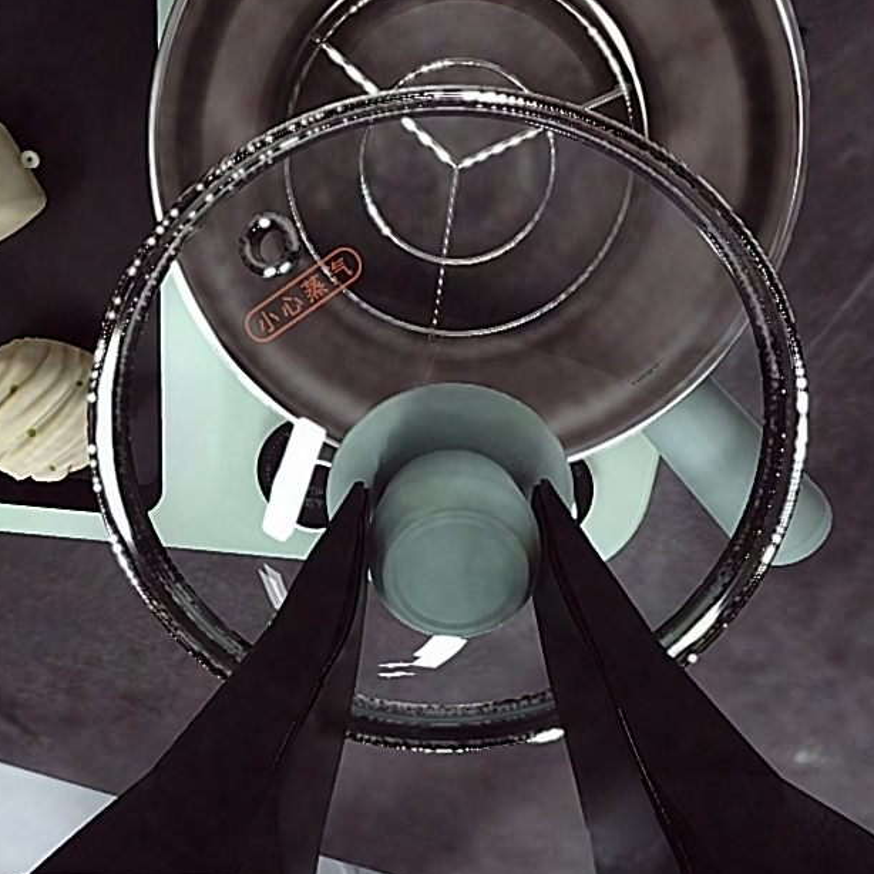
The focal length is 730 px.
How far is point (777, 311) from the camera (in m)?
0.15
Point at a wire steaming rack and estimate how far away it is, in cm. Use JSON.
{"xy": [617, 93], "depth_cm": 22.2}
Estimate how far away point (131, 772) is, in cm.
42.3
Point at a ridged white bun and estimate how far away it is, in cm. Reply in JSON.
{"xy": [12, 424], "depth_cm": 25.9}
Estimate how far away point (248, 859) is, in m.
0.08
